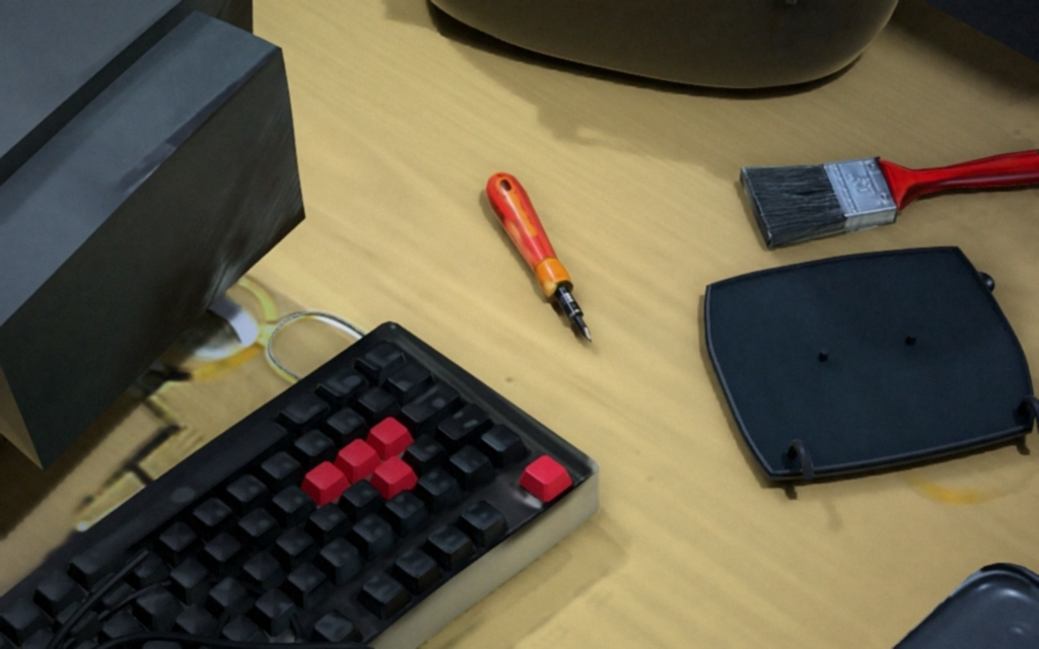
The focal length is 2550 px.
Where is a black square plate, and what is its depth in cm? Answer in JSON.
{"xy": [880, 359], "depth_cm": 121.6}
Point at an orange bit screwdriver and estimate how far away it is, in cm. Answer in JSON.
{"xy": [520, 228], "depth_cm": 125.2}
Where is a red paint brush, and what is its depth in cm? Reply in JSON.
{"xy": [778, 195], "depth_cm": 127.4}
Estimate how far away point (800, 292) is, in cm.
123.8
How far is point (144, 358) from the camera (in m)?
1.093
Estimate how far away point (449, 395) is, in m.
1.157
